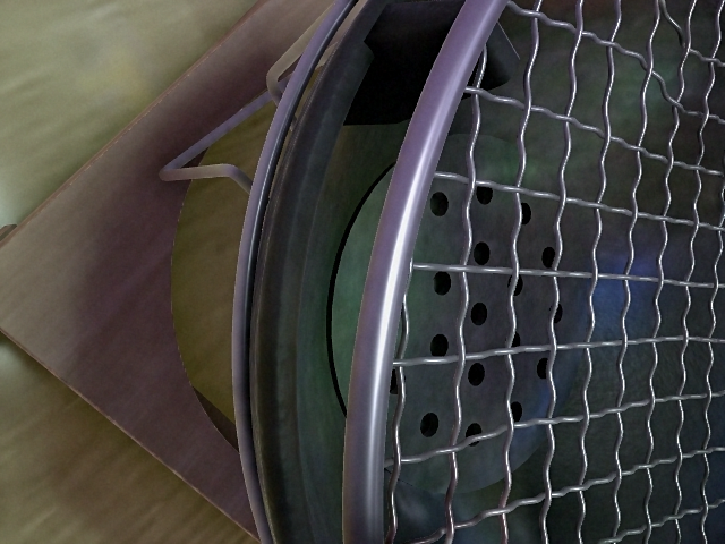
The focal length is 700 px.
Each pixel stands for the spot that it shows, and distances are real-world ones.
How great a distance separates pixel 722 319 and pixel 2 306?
0.258 metres

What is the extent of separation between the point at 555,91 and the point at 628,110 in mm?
32

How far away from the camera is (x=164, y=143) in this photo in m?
0.239

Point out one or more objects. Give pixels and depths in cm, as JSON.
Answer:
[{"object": "grill rack", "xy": [385, 291], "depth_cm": 9.9}]

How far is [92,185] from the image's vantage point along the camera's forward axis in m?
0.225

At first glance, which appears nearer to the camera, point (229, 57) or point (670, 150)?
point (670, 150)

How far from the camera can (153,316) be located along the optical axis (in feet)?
0.781

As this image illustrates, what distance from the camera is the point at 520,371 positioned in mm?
257

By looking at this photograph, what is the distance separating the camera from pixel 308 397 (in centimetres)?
18.9

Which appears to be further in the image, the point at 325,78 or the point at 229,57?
the point at 229,57

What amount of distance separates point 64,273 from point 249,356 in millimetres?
114

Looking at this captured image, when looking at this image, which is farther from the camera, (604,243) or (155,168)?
(604,243)

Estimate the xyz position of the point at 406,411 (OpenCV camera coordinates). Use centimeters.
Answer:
(1.4, 4.5, 22.5)

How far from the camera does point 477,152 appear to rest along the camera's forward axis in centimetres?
24.0

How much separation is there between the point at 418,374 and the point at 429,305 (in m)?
0.023

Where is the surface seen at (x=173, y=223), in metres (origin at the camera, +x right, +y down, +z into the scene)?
(-0.065, -0.017, 0.242)

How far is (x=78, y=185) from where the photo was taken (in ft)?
0.729

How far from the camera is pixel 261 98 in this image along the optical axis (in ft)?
0.842
